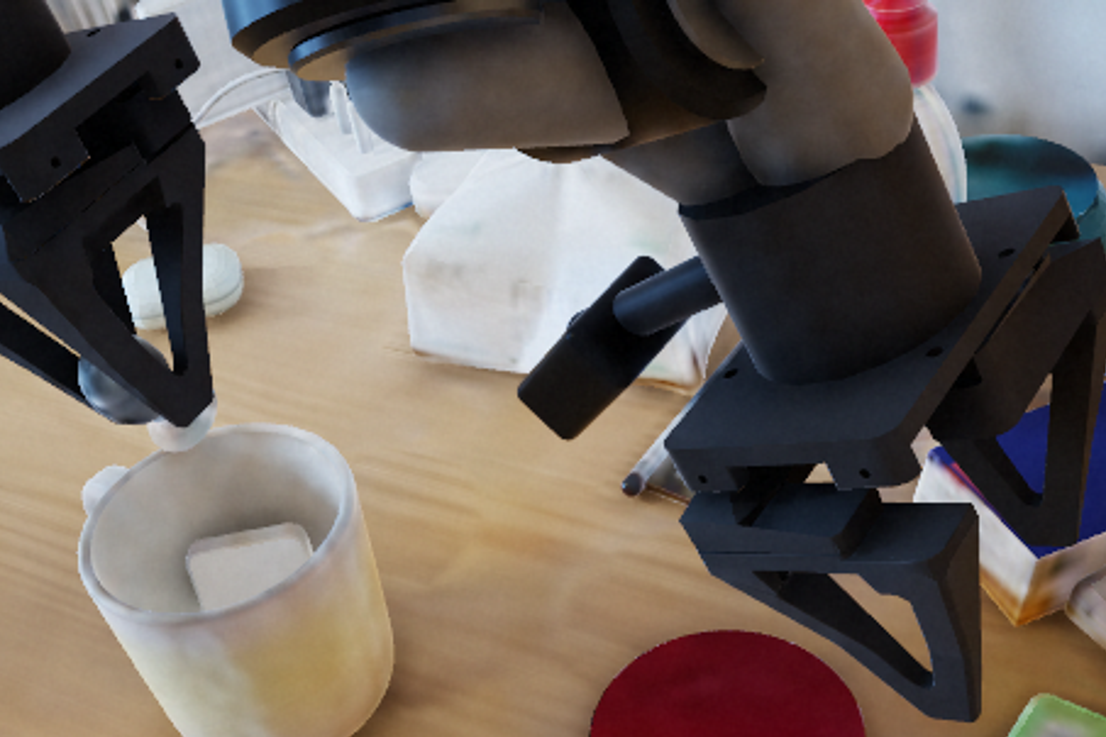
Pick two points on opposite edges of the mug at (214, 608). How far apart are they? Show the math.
Physical size ≈ 8.0 cm
Endpoints: (119, 641), (373, 556)
Size in the image = √((373 - 119)² + (641 - 556)²) = 268 px
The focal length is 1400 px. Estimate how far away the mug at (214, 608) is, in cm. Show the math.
Distance = focal length × physical size / size in the image = 1400 × 8.0 / 268 = 41.8 cm
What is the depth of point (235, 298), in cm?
65.7
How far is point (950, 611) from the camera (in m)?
0.31
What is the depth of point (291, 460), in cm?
46.2
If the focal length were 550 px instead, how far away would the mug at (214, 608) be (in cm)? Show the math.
Distance = focal length × physical size / size in the image = 550 × 8.0 / 268 = 16.4 cm
